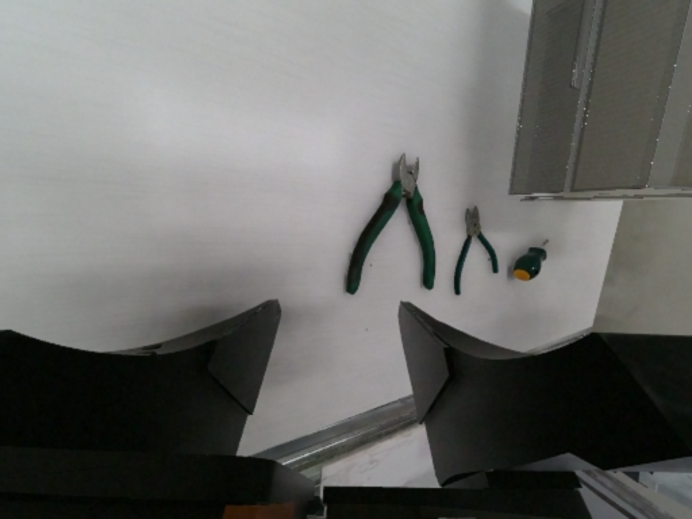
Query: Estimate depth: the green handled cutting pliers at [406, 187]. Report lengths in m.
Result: 0.263
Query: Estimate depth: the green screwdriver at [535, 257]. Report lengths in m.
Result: 0.384
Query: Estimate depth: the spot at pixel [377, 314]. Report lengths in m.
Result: 0.294
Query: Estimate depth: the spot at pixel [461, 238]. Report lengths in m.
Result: 0.338
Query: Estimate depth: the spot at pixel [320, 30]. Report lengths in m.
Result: 0.209
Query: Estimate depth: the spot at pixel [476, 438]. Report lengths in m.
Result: 0.063
